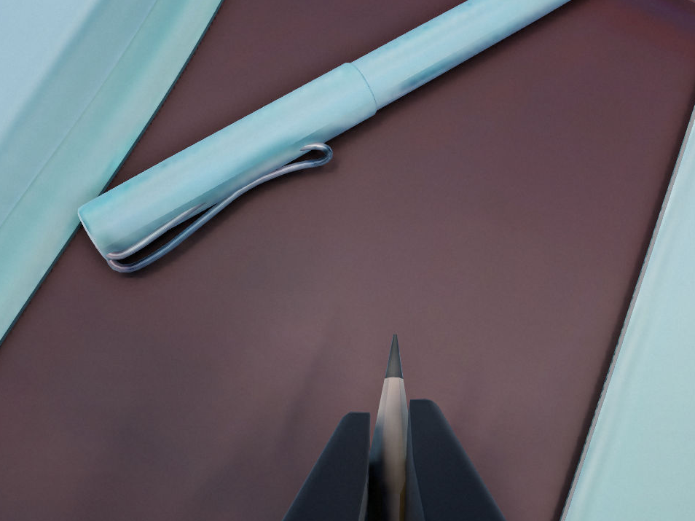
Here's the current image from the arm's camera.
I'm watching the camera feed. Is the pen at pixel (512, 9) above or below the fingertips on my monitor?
above
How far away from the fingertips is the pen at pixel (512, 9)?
approx 4.5 in
